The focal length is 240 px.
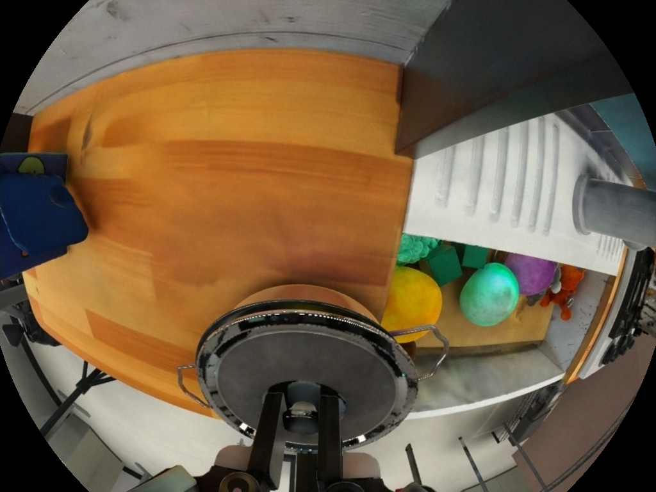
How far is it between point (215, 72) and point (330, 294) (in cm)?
12.1

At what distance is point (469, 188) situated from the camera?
4.14 inches

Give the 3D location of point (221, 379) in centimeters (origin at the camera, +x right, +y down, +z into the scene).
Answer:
(-4.6, 5.8, 8.4)

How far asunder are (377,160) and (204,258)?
95 millimetres

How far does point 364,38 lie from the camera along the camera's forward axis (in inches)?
2.80

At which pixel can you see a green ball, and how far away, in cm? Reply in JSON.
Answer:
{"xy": [479, 296], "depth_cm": 18.2}

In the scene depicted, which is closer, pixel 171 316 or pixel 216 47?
pixel 216 47

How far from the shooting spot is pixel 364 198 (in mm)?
103

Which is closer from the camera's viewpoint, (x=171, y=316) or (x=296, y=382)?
(x=296, y=382)

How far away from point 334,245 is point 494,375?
0.861ft

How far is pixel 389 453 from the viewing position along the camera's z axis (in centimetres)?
103.2

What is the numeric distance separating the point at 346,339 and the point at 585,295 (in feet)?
1.176

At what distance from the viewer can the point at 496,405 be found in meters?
0.985

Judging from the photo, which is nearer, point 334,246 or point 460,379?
point 334,246

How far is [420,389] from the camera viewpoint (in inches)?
7.35

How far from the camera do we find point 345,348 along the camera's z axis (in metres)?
0.079

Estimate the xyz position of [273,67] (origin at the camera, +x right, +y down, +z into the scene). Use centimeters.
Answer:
(-2.5, -8.3, 8.6)

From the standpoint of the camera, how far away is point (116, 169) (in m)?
0.092
